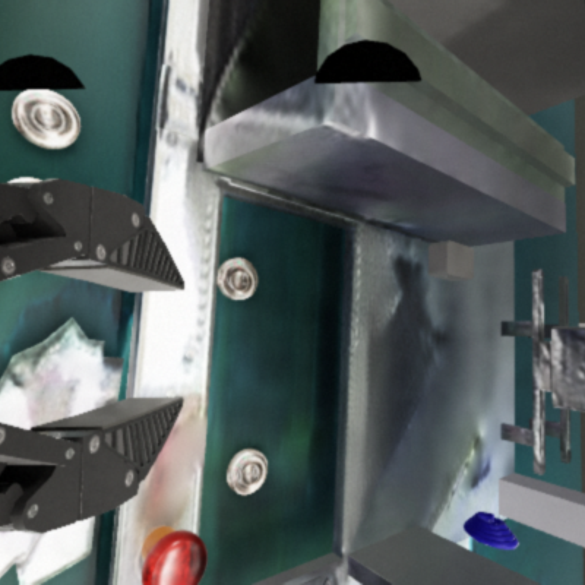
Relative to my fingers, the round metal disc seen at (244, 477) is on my right.
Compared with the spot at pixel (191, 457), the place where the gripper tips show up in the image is higher.
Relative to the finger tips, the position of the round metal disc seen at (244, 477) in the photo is lower.
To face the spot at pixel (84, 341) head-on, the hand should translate 6.6 cm left and 0.1 cm up.
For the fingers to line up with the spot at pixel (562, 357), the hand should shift 30.3 cm right.
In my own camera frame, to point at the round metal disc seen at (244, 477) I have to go down.
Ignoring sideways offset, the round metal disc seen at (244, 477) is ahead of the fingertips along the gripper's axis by 14.4 cm.
